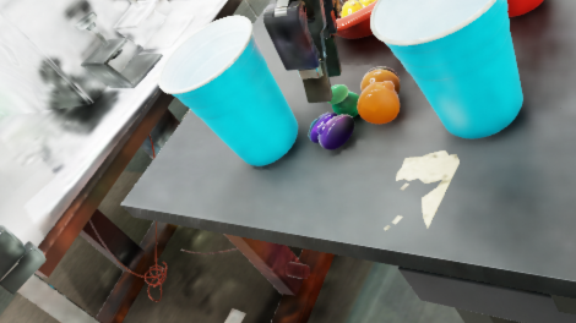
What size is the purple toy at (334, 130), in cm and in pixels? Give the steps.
True span ≈ 3.7 cm
Endpoints: (313, 120), (349, 137)
Apparent span = √((349 − 313)² + (137 − 120)²) = 40 px
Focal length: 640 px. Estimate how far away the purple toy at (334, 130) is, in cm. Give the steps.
Depth = focal length × true span ÷ apparent span = 640 × 3.7 ÷ 40 = 59.2 cm
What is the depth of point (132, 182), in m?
2.18
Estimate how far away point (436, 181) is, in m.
0.49
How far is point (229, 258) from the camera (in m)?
1.68
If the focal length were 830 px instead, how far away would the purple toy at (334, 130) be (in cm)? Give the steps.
Depth = focal length × true span ÷ apparent span = 830 × 3.7 ÷ 40 = 76.8 cm
